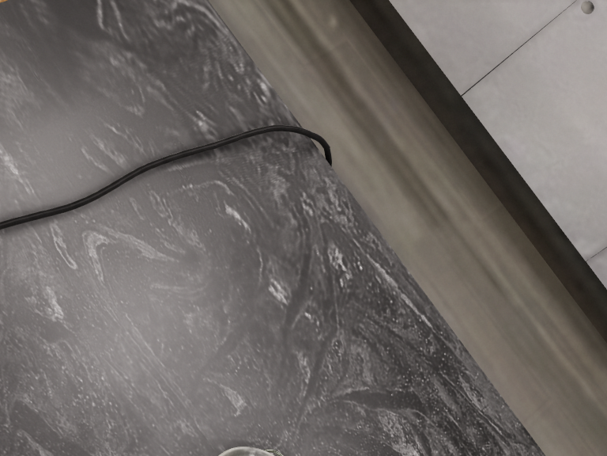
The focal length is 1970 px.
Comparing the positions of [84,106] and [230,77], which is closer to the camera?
[84,106]

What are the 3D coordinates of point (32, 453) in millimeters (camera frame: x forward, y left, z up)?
(1767, 242, -201)

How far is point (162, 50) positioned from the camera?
2108mm

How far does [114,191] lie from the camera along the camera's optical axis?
6.469ft

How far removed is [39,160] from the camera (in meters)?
1.934

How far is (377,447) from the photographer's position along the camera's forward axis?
2017 millimetres

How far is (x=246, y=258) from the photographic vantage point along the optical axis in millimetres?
2035

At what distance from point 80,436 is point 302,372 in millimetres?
288

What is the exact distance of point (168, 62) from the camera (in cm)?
210.5

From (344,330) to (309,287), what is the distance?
0.058 m

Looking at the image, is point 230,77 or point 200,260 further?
point 230,77

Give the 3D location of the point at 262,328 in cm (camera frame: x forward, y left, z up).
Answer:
(200.2, 4.1, -10.2)

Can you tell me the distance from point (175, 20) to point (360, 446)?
0.507m

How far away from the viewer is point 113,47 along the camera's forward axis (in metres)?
2.066

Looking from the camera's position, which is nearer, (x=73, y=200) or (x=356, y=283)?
(x=73, y=200)

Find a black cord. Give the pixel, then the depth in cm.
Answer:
(199, 149), 205.3 cm

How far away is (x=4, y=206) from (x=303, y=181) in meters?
0.386

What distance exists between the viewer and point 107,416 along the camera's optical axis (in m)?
1.834
